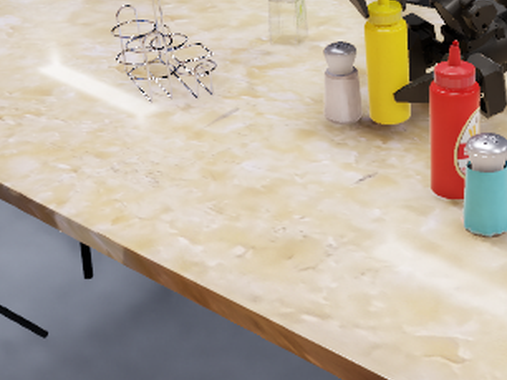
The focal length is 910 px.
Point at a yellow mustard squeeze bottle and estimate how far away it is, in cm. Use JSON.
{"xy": [381, 52], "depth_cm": 98.5}
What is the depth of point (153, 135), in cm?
107.3
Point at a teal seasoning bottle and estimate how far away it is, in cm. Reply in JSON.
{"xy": [491, 216], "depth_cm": 82.1}
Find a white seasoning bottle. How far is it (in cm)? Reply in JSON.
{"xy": [335, 93], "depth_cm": 104.8}
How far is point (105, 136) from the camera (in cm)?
107.8
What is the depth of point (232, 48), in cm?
130.7
